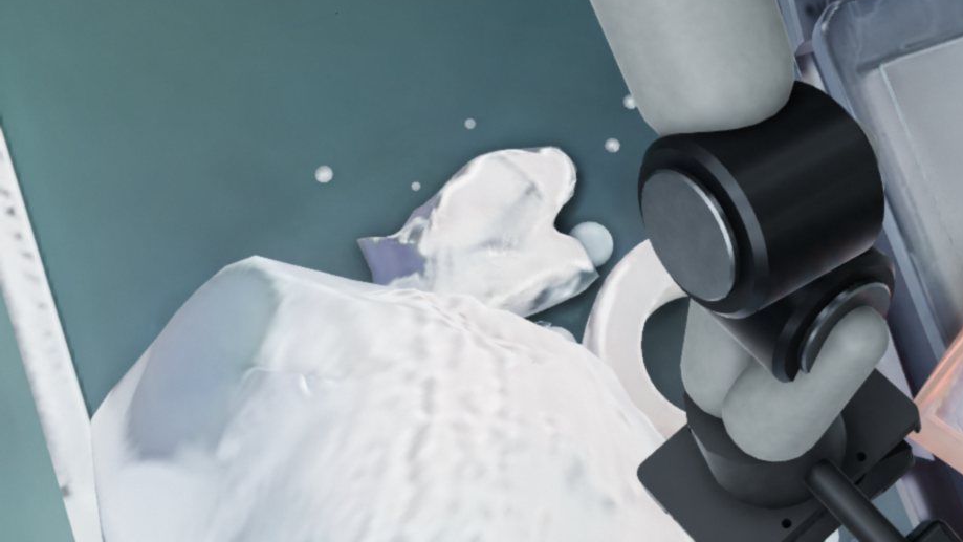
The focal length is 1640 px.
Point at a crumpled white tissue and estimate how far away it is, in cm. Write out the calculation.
Pixel: (480, 257)
Endpoints: (367, 263), (554, 225)
Apparent span = sqrt((554 - 367)**2 + (263 - 225)**2) = 191 px
Real span ~ 10.3 cm
Distance from the camera = focal length * real span / apparent span = 1640 * 10.3 / 191 = 88.4 cm
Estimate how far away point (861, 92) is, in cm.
89.5
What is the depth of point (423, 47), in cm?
92.6
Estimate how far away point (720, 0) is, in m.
0.504
